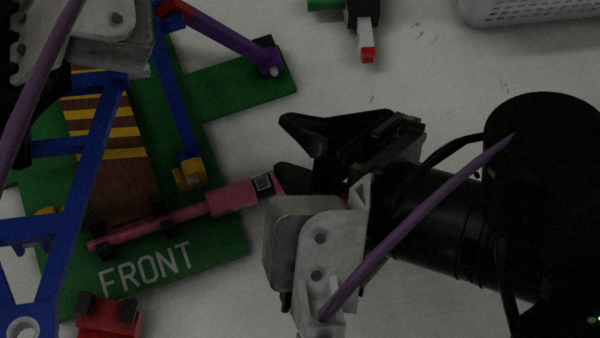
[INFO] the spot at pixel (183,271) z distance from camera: 24.3 inches
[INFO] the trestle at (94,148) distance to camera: 19.9 inches
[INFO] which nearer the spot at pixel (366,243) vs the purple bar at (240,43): the spot at pixel (366,243)
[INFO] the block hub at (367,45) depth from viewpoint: 26.6 inches
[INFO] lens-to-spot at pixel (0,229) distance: 18.7 inches
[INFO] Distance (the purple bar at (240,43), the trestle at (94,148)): 6.7 inches
